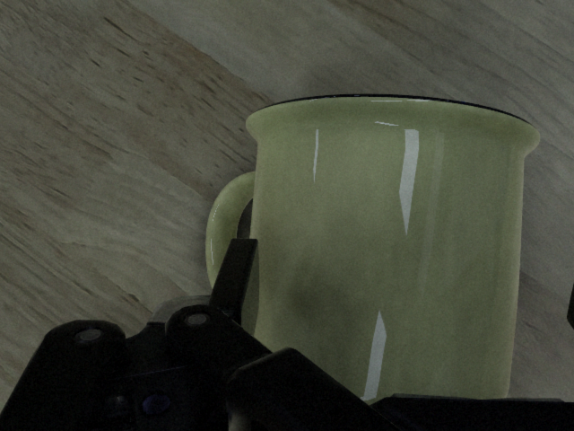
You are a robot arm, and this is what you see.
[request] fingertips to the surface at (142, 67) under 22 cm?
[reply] yes
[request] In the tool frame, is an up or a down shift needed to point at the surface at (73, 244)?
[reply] down
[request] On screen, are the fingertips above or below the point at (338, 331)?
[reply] above
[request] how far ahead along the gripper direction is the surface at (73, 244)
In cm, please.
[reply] 7.4 cm
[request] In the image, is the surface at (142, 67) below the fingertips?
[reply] no
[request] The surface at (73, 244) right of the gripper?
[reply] no
